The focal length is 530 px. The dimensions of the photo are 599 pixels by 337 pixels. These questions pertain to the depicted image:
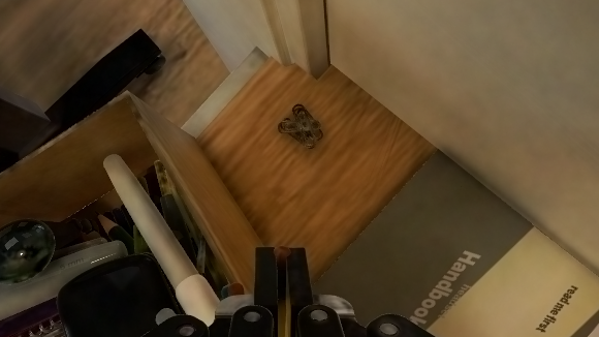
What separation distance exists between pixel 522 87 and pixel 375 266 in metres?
0.158

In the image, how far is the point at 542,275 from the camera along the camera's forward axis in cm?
31.7

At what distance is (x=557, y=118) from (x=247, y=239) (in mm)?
172

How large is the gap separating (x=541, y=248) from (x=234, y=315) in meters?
0.233

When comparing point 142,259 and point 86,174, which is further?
point 86,174

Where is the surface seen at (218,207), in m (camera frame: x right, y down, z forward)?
(-0.044, 0.021, 0.285)

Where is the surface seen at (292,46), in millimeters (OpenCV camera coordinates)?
(-5, -74, 322)

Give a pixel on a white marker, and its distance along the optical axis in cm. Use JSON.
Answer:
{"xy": [157, 227], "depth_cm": 26.6}

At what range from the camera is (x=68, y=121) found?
103.3cm

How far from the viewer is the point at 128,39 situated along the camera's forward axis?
3.485ft

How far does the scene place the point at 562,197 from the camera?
26.2 centimetres

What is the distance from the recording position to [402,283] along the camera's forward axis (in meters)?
0.324

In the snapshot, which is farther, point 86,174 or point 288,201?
point 288,201

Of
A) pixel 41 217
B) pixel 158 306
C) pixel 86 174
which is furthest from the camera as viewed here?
pixel 41 217

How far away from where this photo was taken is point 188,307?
0.801 feet

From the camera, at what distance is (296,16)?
0.264 meters

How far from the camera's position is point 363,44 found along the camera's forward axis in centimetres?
28.3

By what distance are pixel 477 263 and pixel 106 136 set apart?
224 mm
